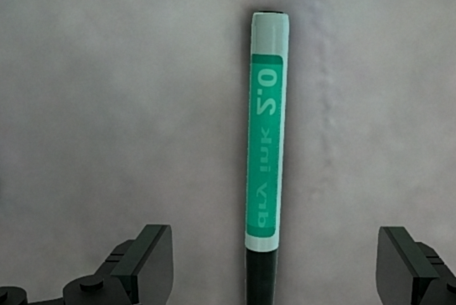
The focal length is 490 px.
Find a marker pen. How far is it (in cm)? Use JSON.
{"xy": [264, 49], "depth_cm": 21.0}
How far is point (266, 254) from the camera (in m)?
0.235
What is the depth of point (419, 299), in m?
0.116
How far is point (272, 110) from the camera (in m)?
0.217
